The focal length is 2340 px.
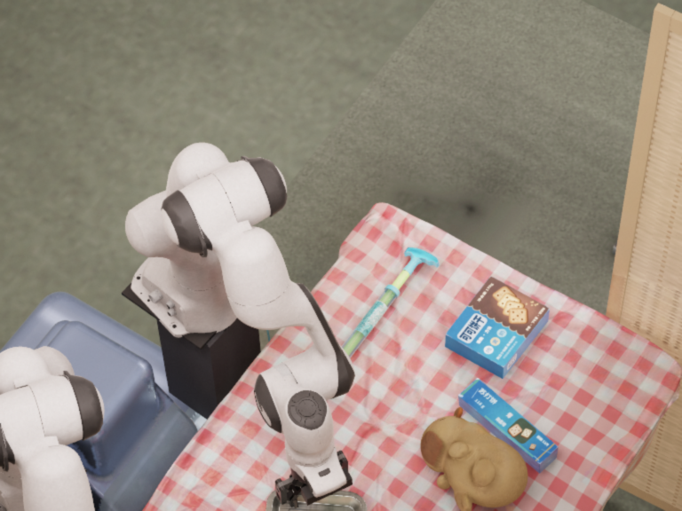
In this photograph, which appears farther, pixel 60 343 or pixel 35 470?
pixel 60 343

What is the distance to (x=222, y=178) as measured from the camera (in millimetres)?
3925

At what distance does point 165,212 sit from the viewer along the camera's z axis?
12.861 feet

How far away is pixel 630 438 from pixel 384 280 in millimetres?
578

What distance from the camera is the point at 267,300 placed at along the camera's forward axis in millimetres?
3940

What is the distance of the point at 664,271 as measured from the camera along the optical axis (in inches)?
170.24

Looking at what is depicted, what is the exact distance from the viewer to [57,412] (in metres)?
3.724

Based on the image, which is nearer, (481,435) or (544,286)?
(481,435)

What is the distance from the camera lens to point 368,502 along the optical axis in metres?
4.334

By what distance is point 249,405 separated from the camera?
4444 mm

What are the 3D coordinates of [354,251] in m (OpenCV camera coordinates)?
(0.027, -0.008, 4.621)

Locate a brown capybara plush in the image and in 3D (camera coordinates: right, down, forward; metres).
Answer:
[484,482], at (0.259, 0.410, 4.217)

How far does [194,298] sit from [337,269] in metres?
0.319

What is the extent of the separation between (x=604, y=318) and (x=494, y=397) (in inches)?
11.88

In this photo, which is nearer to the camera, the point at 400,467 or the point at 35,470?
the point at 35,470

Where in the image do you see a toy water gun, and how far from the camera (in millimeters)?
(377, 312), 4513 millimeters

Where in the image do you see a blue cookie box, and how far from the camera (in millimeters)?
(501, 427), 4356 millimeters

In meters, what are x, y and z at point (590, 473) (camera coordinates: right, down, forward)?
(0.465, 0.407, 4.358)

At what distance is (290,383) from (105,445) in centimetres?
51.7

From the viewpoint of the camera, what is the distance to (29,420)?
3.711 m
